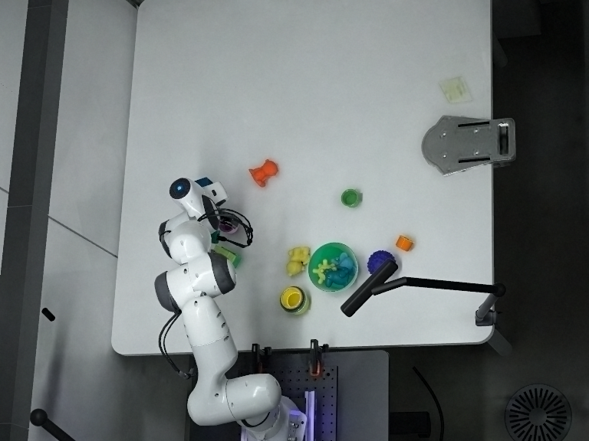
Question: Exceeds 0.05 m in width: the yellow sticky note?
Answer: yes

